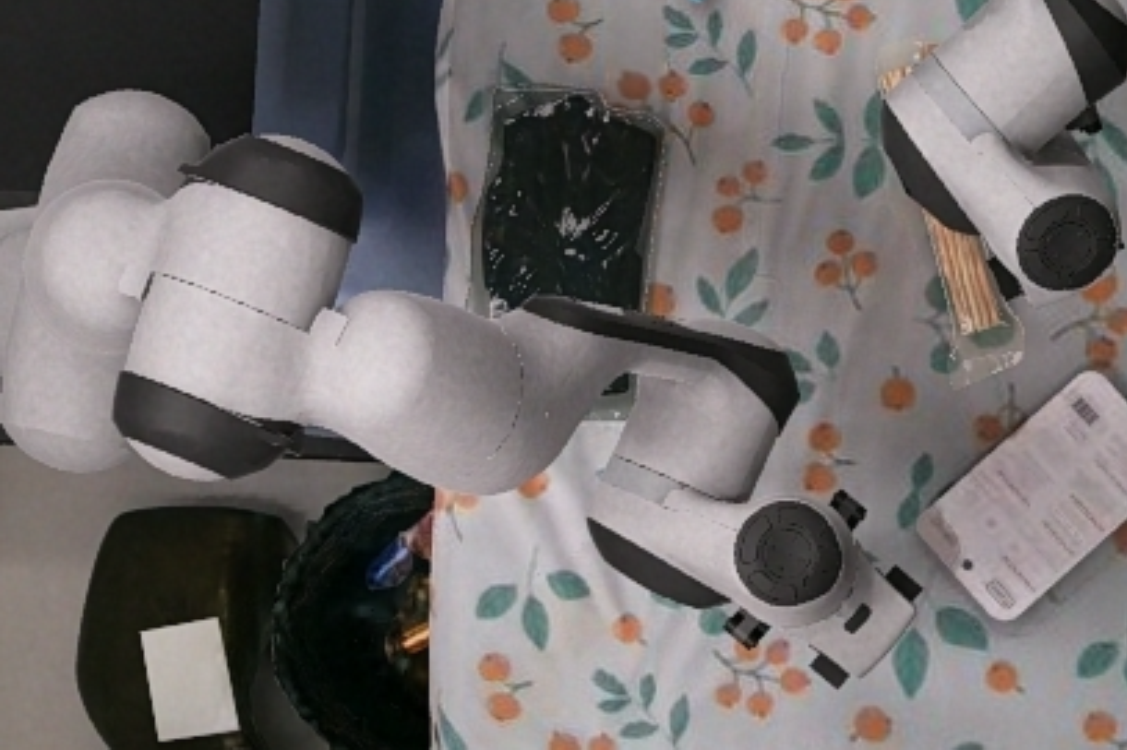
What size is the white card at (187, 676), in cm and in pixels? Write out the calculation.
Real span: about 9.0 cm
Endpoints: (178, 626), (199, 735)
Span in pixels = sqrt((199 - 178)^2 + (735 - 626)^2) = 111 px
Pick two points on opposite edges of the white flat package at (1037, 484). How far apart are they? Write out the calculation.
Real span: about 10.1 cm
Endpoints: (1000, 442), (1093, 547)
Span in pixels = sqrt((1093 - 1000)^2 + (547 - 442)^2) = 140 px
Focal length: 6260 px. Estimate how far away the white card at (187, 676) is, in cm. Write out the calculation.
Distance = focal length * real span / span in pixels = 6260 * 9.0 / 111 = 507.6 cm
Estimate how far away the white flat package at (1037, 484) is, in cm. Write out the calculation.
Distance = focal length * real span / span in pixels = 6260 * 10.1 / 140 = 451.6 cm
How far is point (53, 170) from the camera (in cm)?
414.0
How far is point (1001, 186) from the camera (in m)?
4.104
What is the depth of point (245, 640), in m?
5.092
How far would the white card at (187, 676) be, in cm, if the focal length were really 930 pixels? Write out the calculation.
Distance = focal length * real span / span in pixels = 930 * 9.0 / 111 = 75.4 cm
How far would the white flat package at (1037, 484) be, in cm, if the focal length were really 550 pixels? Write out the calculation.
Distance = focal length * real span / span in pixels = 550 * 10.1 / 140 = 39.7 cm
